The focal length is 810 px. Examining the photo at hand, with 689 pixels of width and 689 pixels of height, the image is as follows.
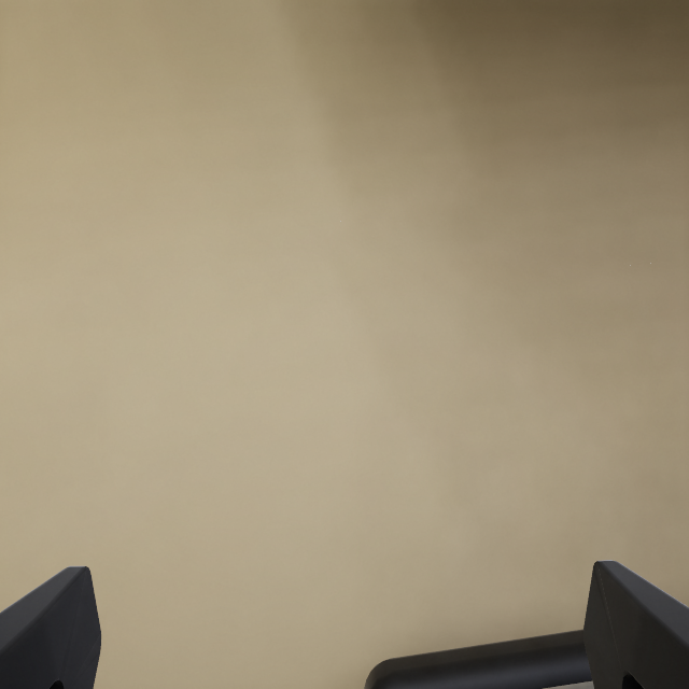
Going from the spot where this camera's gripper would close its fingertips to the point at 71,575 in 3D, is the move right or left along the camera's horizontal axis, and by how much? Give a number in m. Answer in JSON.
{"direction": "left", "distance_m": 0.035}

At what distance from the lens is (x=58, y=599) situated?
0.317 feet

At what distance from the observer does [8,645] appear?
83mm

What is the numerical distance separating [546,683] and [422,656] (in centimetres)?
9.3

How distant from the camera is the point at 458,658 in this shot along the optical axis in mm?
596

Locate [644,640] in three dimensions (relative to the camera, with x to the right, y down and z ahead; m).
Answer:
(0.034, 0.034, 0.092)

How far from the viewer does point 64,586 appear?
0.100 metres

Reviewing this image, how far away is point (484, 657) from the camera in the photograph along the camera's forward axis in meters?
0.591

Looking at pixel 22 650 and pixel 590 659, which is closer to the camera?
pixel 22 650

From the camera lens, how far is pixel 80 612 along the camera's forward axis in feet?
0.343

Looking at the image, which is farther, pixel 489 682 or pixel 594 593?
pixel 489 682

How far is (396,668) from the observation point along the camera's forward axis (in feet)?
1.950

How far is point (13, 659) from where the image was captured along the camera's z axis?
3.31 inches

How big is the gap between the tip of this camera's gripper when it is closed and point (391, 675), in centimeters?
51.6

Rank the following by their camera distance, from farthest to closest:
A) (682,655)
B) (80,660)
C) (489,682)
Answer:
(489,682), (80,660), (682,655)

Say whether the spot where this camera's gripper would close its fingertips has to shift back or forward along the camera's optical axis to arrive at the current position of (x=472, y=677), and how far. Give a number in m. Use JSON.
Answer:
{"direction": "forward", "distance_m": 0.463}

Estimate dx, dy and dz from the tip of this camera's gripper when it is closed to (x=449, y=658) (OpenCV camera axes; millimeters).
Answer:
(78, 198, 486)

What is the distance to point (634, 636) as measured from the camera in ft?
0.309

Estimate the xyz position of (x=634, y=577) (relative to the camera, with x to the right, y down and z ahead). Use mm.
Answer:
(36, 29, 101)

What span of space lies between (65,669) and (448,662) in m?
0.540

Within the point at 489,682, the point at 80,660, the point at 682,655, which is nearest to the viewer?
the point at 682,655

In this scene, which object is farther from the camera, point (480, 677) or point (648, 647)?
point (480, 677)

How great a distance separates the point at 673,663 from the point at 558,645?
0.556 meters

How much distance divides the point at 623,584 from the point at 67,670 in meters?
0.069

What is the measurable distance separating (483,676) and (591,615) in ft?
1.672

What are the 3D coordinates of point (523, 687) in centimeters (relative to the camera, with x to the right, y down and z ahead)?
(12.7, 24.2, 56.9)
